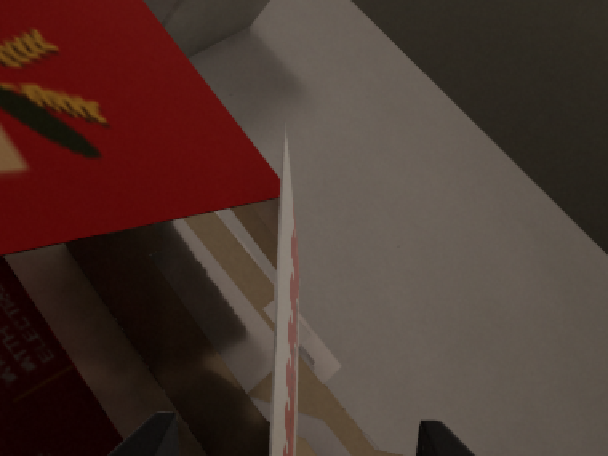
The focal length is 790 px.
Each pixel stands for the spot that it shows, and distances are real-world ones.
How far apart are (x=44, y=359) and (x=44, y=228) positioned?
168 millimetres

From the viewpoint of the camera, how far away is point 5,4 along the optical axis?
14.3 centimetres

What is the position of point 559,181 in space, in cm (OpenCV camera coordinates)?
(39.5, -7.2, 124.2)

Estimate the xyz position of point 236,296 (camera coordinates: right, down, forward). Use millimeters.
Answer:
(-30, 30, 344)

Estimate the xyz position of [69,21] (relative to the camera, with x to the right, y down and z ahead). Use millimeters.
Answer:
(-47, -41, 156)

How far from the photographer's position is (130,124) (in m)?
0.15

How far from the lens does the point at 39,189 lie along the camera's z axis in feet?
0.38

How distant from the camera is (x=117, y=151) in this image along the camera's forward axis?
5.44 inches

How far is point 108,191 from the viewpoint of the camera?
12.9 centimetres

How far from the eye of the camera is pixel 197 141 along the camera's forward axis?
161mm

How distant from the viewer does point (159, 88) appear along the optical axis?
0.16 meters

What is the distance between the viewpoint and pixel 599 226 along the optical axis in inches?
48.62

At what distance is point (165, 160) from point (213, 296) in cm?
19.2

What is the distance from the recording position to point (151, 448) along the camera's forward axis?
9.5 centimetres
